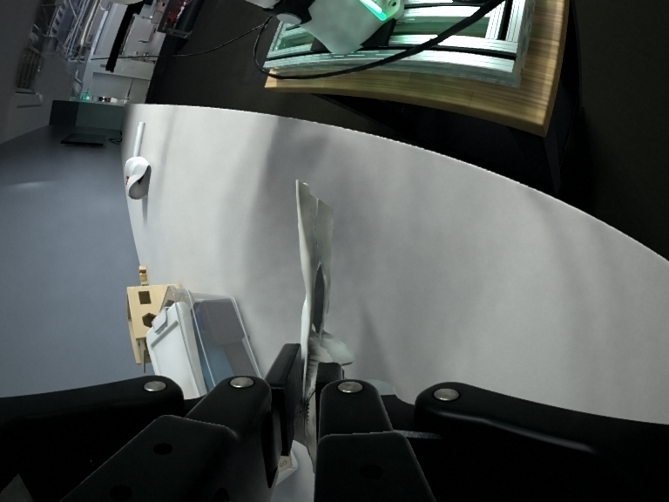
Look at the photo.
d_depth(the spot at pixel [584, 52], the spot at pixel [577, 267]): 471 millimeters
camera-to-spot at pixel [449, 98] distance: 310 millimeters
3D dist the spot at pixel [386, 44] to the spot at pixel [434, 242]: 296 millimeters
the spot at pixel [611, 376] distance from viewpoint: 108 millimeters
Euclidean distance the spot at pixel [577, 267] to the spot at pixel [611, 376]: 74 millimeters
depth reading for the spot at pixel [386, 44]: 321 millimeters
